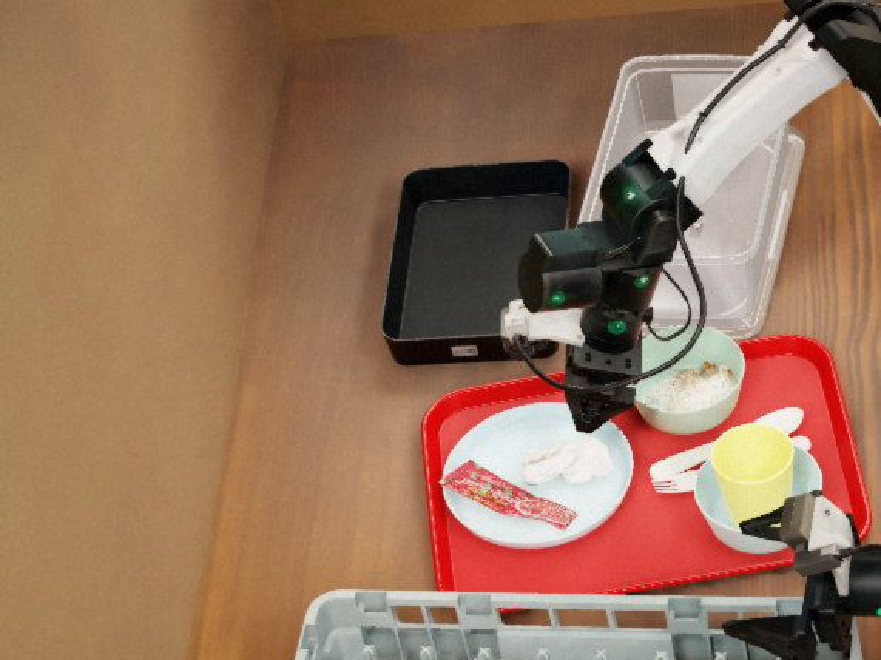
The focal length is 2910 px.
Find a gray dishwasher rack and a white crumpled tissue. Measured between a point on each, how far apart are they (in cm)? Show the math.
Gray dishwasher rack: at (341, 639), depth ~ 264.8 cm
White crumpled tissue: at (583, 468), depth ~ 280.3 cm
Offset across the image ~ 27.1 cm
Depth offset = 280.3 - 264.8 = 15.5 cm
Straight-line distance = sqrt(offset across the image**2 + depth offset**2) = sqrt(27.1**2 + 15.5**2) = 31.2 cm
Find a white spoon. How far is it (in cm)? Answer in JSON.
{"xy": [661, 468], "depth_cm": 279.7}
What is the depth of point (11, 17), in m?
2.329
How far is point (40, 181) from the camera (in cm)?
237.8
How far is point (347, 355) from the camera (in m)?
2.994
